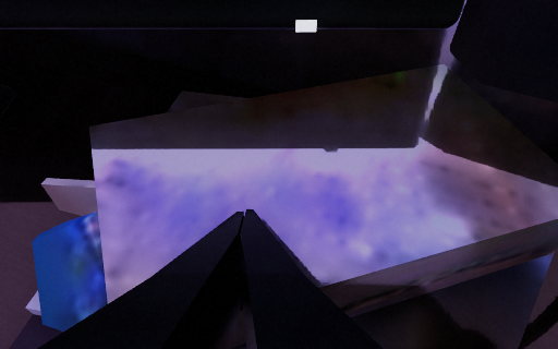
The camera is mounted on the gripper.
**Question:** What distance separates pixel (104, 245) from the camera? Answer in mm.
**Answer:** Somewhere near 102 mm.

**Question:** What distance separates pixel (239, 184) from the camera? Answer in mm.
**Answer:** Somewhere near 116 mm.

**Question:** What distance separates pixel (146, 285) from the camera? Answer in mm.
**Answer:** Somewhere near 62 mm.

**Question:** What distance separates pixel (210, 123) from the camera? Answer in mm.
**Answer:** Somewhere near 133 mm.

